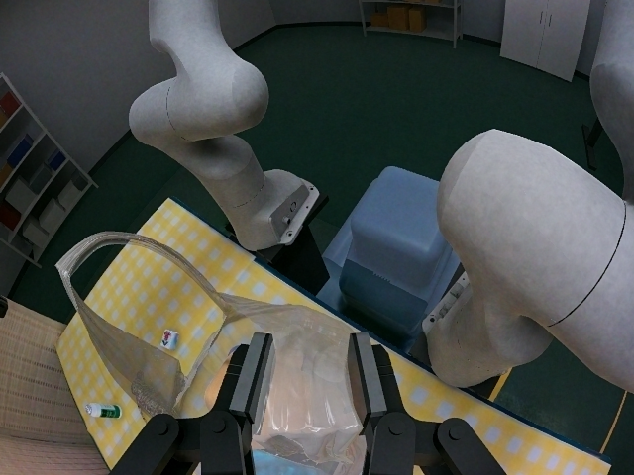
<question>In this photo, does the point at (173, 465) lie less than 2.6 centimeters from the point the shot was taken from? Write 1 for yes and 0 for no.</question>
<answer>0</answer>
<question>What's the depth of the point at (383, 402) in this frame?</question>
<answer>7.6 centimeters.</answer>
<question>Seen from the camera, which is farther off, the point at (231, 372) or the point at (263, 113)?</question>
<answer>The point at (263, 113).</answer>
